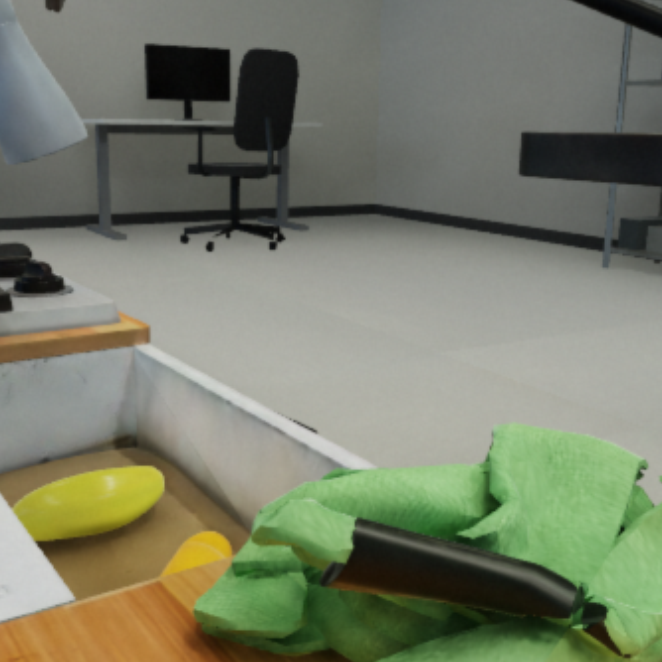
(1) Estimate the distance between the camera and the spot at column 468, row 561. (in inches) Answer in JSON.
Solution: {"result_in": 7.8}
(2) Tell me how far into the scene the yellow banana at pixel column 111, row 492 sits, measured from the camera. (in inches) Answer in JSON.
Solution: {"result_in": 18.6}
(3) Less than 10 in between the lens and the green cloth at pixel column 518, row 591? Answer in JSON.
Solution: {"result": true}
